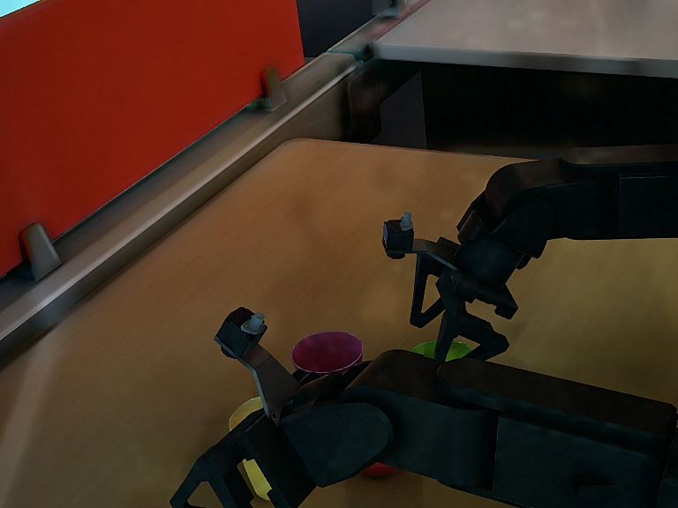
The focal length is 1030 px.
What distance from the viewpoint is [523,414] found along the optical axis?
2.090 ft

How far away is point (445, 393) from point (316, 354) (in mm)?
462

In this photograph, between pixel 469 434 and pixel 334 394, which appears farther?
pixel 334 394

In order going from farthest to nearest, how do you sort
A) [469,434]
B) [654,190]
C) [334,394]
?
[654,190]
[334,394]
[469,434]

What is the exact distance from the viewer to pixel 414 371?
69.3 cm

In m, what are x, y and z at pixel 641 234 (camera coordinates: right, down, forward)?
(0.280, -0.018, 0.950)

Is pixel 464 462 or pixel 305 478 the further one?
pixel 305 478

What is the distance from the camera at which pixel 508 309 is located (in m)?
0.96

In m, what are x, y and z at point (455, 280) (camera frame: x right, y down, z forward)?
(0.108, 0.025, 0.954)

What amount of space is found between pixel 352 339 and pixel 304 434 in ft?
1.30

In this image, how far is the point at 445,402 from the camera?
657 mm

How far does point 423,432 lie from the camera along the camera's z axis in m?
0.67

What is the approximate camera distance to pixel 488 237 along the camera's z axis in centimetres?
95.4

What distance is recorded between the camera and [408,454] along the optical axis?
0.68m

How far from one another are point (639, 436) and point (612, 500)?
1.81 inches

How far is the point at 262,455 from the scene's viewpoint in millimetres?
713

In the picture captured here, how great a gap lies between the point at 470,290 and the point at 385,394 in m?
0.29

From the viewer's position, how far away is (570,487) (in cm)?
63.2

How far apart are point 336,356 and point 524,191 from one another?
1.001 ft

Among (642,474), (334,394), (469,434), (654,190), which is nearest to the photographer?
(642,474)

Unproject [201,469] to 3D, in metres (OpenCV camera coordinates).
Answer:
(-0.095, 0.149, 0.708)

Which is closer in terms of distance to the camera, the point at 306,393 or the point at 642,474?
the point at 642,474

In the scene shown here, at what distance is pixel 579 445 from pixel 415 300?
44.9 centimetres
